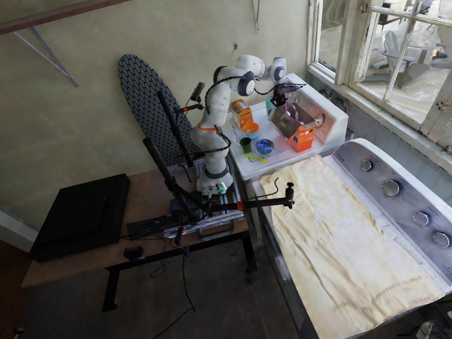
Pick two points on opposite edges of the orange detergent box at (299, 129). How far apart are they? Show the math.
Actual size ≈ 30.6 cm
Endpoints: (278, 106), (311, 143)
Apparent size = √((311 - 278)² + (143 - 106)²) = 50 px
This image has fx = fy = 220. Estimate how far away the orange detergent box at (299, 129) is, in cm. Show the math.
Distance = focal length · actual size / apparent size = 220 · 30.6 / 50 = 134.6 cm
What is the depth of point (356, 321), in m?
0.761
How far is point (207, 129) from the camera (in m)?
1.091
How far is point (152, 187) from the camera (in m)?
1.462
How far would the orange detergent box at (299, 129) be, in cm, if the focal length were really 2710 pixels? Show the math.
Distance = focal length · actual size / apparent size = 2710 · 30.6 / 50 = 1658.5 cm
